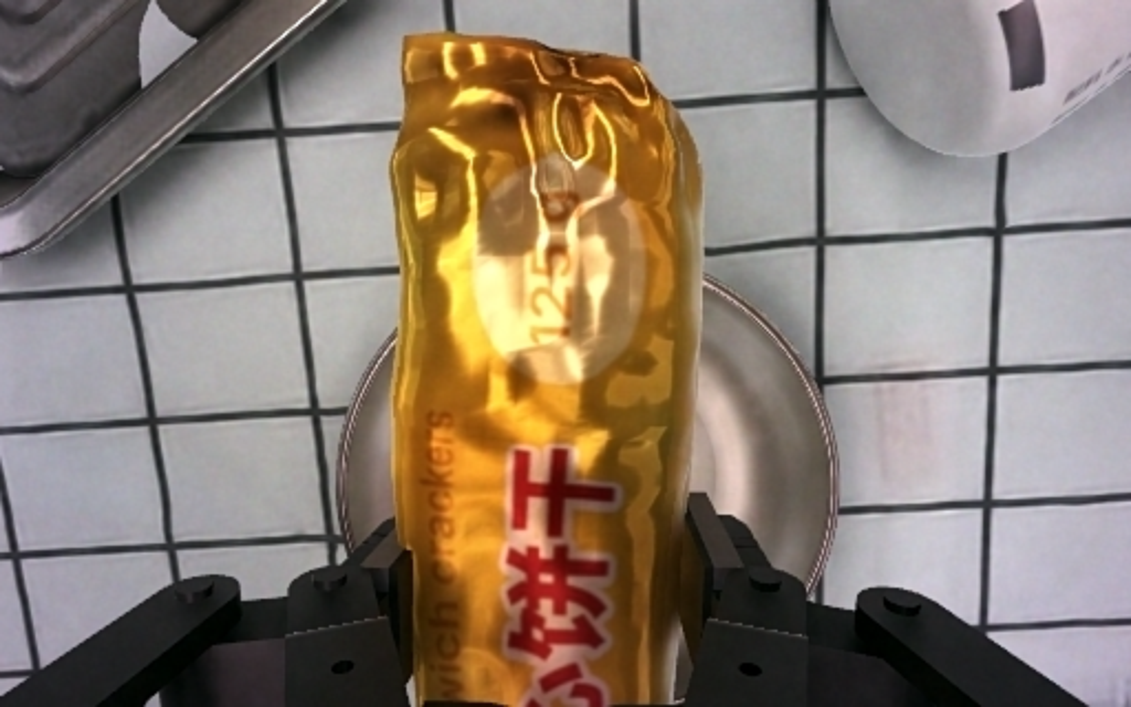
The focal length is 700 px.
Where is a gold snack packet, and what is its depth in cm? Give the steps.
Pixel: (597, 328)
Edge pixels: (393, 368), (697, 368)
Apparent span = 697 − 393 = 304 px
Physical span ≈ 4.8 cm
Depth = focal length × physical span / apparent span = 700 × 4.8 / 304 = 11.1 cm
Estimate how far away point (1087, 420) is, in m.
0.188
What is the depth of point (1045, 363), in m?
0.186
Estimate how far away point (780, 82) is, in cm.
17.6
